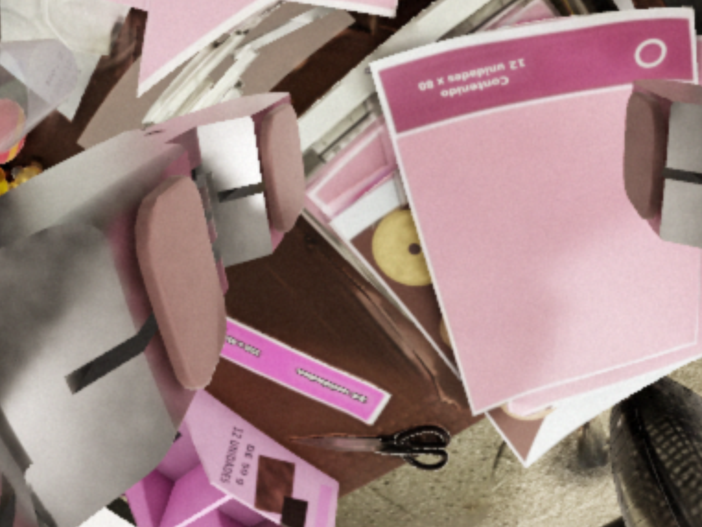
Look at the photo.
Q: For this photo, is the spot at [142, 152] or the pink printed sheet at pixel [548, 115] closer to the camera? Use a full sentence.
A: The spot at [142, 152] and the pink printed sheet at pixel [548, 115] differ in depth, and the closer of them is the spot at [142, 152].
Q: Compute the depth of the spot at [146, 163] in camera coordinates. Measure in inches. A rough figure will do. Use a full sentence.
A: From where the picture was taken, the spot at [146, 163] is about 3 inches away.
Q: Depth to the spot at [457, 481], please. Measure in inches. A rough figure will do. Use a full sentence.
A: The camera is separated from the spot at [457, 481] by 67 inches.
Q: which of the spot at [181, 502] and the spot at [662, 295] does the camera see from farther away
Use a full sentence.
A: Of the spot at [181, 502] and the spot at [662, 295], the more remote from the camera is the spot at [181, 502].
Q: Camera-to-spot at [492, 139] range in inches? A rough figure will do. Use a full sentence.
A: The picture puts the spot at [492, 139] at a depth of 13 inches.
